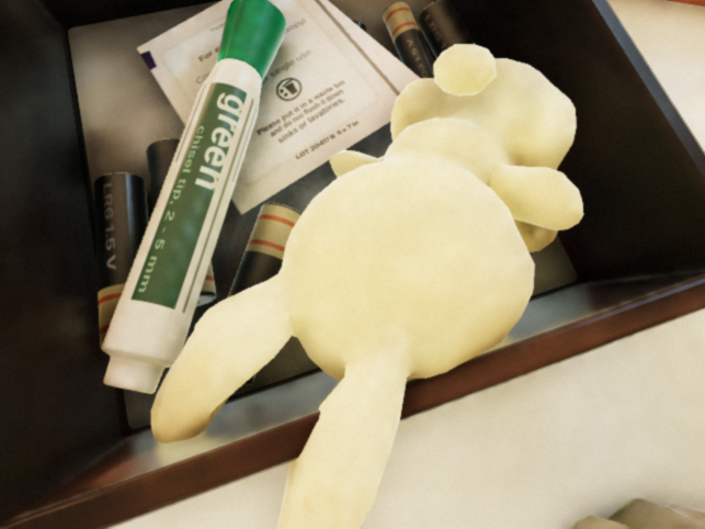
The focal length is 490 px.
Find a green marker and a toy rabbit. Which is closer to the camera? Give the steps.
Green marker: pixel (185, 244), depth ≈ 11.8 cm
Toy rabbit: pixel (429, 206), depth ≈ 9.6 cm
Comparison: 9.6 < 11.8
Answer: toy rabbit
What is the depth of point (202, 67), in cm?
16.4
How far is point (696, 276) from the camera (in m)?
0.111
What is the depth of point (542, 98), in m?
0.126
